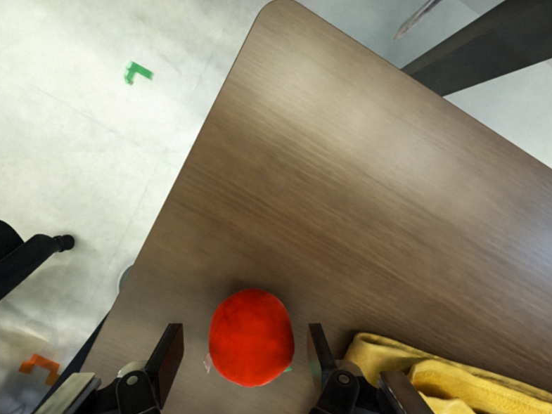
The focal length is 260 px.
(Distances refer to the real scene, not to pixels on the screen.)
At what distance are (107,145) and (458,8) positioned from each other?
1144 millimetres

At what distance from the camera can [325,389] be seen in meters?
0.10

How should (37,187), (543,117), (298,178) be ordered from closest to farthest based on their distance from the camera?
(298,178) → (37,187) → (543,117)

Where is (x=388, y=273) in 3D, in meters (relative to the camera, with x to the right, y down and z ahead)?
(0.074, 0.045, 0.179)

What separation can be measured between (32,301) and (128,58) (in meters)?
0.92

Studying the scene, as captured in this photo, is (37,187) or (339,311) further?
(37,187)

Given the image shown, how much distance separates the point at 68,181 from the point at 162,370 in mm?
973

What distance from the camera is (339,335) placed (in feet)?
0.60

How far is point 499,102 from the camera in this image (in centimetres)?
87.1

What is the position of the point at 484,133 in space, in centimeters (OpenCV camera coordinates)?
(12.5, -4.3, 16.7)

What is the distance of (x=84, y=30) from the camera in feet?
2.51

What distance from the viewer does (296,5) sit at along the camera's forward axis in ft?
0.48

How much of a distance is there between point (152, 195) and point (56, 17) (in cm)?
58.4

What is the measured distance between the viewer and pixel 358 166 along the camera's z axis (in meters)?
0.17

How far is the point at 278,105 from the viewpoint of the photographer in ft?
0.51

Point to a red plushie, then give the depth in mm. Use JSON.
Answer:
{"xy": [238, 342], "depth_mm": 130}

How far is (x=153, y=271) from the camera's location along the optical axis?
0.17 meters

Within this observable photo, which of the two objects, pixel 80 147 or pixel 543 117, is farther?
pixel 543 117
